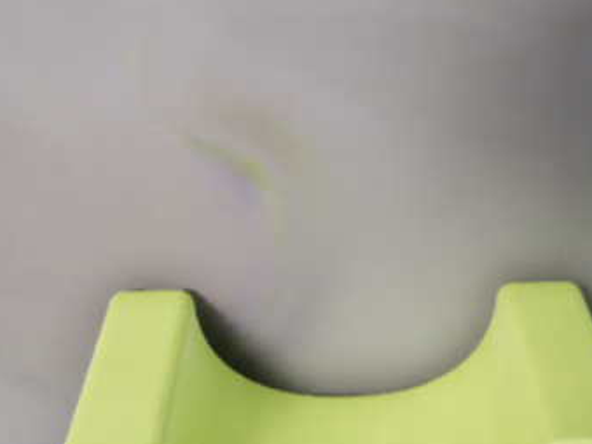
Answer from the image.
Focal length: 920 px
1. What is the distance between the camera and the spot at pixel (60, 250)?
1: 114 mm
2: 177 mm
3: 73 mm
1
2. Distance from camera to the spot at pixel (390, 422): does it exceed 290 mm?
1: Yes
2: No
2
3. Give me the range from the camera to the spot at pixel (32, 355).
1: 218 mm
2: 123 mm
2
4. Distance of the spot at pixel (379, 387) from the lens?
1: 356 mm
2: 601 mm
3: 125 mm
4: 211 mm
3
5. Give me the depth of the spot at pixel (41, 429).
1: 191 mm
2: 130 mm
2
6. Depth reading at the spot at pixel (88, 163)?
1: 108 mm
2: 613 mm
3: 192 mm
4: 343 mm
1
